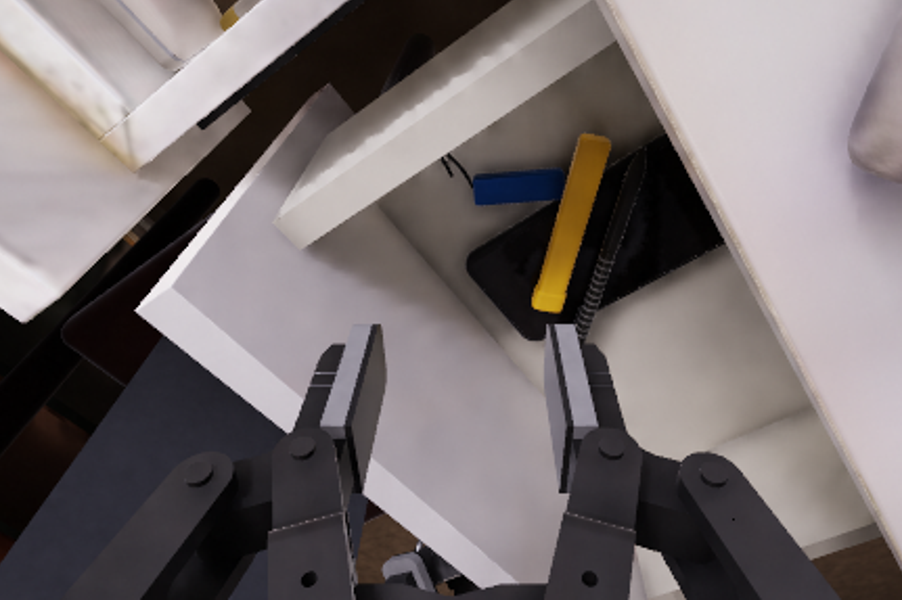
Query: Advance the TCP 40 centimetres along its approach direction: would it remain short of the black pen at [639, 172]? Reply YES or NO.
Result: NO.
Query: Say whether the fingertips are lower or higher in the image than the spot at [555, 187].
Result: In the image, the fingertips appear lower than the spot at [555, 187].
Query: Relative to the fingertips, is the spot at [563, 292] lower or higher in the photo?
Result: In the photo, the spot at [563, 292] appears higher than the fingertips.
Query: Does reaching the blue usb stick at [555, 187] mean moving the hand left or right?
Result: Looks like right.
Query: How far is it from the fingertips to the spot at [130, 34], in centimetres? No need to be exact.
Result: I estimate 20 centimetres.
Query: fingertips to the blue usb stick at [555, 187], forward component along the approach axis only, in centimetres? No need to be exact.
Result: 17 centimetres more.
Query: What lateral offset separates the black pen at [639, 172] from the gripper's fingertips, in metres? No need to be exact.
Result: 0.08 metres to the right to line up with the black pen at [639, 172].
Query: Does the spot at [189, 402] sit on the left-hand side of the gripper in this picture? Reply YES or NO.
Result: YES.
